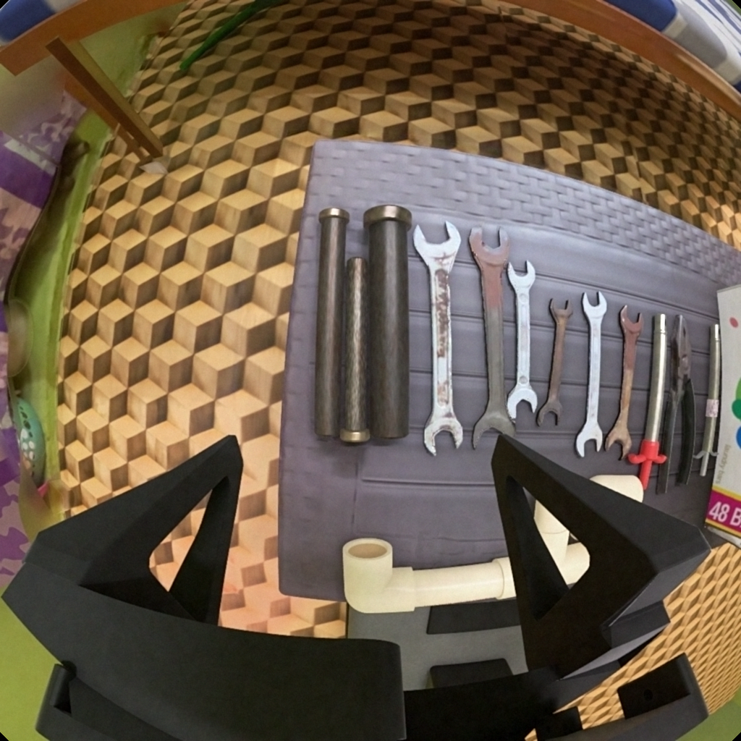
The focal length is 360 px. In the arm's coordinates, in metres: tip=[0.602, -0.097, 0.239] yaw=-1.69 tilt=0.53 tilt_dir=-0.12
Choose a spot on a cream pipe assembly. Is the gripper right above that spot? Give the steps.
Cream pipe assembly: at (455, 585)
Where the gripper would land: (365, 408)
Error right in the picture ≈ 0.074 m
Error up in the picture ≈ -0.146 m
Picture right, in the arm's axes = (cos(yaw), sin(yaw)) = (cos(-1.69), sin(-1.69)) = (-0.119, -0.993)
Picture up, in the arm's axes = (-sin(yaw), cos(yaw)) = (0.993, -0.119)
Move = error right × picture right + error up × picture up = 0.074 × (-0.119, -0.993) + (-0.146) × (0.993, -0.119) = (-0.154, -0.056) m
Goal = tip + move = (0.602, -0.097) + (-0.154, -0.056) = (0.448, -0.153) m
Length of the move = √((-0.154)² + (-0.056)²) = 0.164 m
Lined up (within 0.02 m)? 0.164 ≥ 0.02, so no
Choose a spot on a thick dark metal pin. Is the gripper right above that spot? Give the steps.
Thick dark metal pin: at (389, 240)
Where the gripper would land: (365, 408)
Error right in the picture ≈ 0.018 m
Error up in the picture ≈ 0.123 m
Picture right, in the arm's axes = (cos(yaw), sin(yaw)) = (cos(-1.69), sin(-1.69)) = (-0.119, -0.993)
Picture up, in the arm's axes = (-sin(yaw), cos(yaw)) = (0.993, -0.119)
Move = error right × picture right + error up × picture up = 0.018 × (-0.119, -0.993) + 0.123 × (0.993, -0.119) = (0.120, -0.033) m
Goal = tip + move = (0.602, -0.097) + (0.120, -0.033) = (0.722, -0.130) m
Length of the move = √(0.120² + (-0.033)²) = 0.124 m
Lined up (within 0.02 m)? 0.124 ≥ 0.02, so no
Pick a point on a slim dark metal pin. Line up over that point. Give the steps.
Slim dark metal pin: at (323, 399)
Where the gripper would land: (365, 408)
Error right in the picture ≈ -0.031 m
Error up in the picture ≈ 0.007 m
Picture right, in the arm's axes = (cos(yaw), sin(yaw)) = (cos(-1.69), sin(-1.69)) = (-0.119, -0.993)
Picture up, in the arm's axes = (-sin(yaw), cos(yaw)) = (0.993, -0.119)
Move = error right × picture right + error up × picture up = -0.031 × (-0.119, -0.993) + 0.007 × (0.993, -0.119) = (0.011, 0.030) m
Goal = tip + move = (0.602, -0.097) + (0.011, 0.030) = (0.613, -0.067) m
Length of the move = √(0.011² + 0.030²) = 0.032 m
Lined up to begin with (within 0.02 m)? 0.032 ≥ 0.02, so no
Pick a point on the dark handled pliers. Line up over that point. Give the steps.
Dark handled pliers: at (681, 391)
Where the gripper would land: (365, 408)
Error right in the picture ≈ 0.336 m
Error up in the picture ≈ 0.007 m
Picture right, in the arm's axes = (cos(yaw), sin(yaw)) = (cos(-1.69), sin(-1.69)) = (-0.119, -0.993)
Picture up, in the arm's axes = (-sin(yaw), cos(yaw)) = (0.993, -0.119)
Move = error right × picture right + error up × picture up = 0.336 × (-0.119, -0.993) + 0.007 × (0.993, -0.119) = (-0.033, -0.334) m
Goal = tip + move = (0.602, -0.097) + (-0.033, -0.334) = (0.569, -0.431) m
Length of the move = √((-0.033)² + (-0.334)²) = 0.336 m
Lined up to begin with (within 0.02 m)? 0.336 ≥ 0.02, so no
